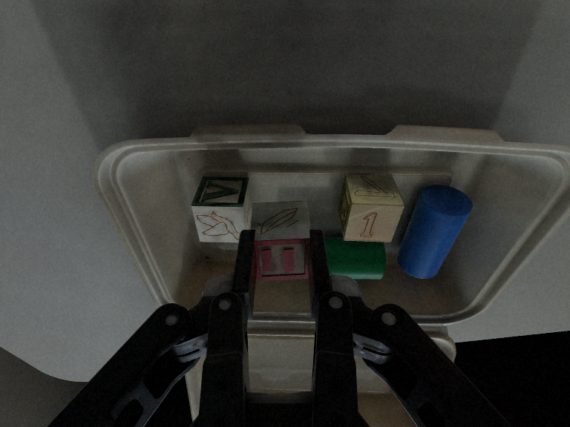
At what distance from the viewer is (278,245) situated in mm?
144

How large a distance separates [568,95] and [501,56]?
4.8 cm

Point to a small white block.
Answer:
(230,203)

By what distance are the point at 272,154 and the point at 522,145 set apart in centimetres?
12.4

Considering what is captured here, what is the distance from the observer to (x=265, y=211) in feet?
0.517

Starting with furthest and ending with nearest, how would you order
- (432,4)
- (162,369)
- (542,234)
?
(542,234), (432,4), (162,369)

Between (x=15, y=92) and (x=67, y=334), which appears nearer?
(x=15, y=92)

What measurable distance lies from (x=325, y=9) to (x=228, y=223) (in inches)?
4.78

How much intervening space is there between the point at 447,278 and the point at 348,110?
15.5 centimetres

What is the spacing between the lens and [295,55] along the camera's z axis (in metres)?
0.155

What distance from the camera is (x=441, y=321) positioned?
0.753ft

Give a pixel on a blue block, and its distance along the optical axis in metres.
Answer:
(424, 229), 0.185 metres

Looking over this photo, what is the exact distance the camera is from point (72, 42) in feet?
0.505

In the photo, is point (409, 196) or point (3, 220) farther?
point (3, 220)

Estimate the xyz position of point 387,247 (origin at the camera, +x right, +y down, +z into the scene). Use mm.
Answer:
(79, 26, 232)

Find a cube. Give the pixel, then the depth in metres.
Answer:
(283, 239), 0.141 metres

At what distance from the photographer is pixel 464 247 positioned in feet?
0.697

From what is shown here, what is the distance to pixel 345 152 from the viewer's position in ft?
0.598

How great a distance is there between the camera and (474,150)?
0.454ft

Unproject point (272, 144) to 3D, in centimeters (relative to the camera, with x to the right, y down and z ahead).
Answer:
(-0.6, -3.2, 13.8)
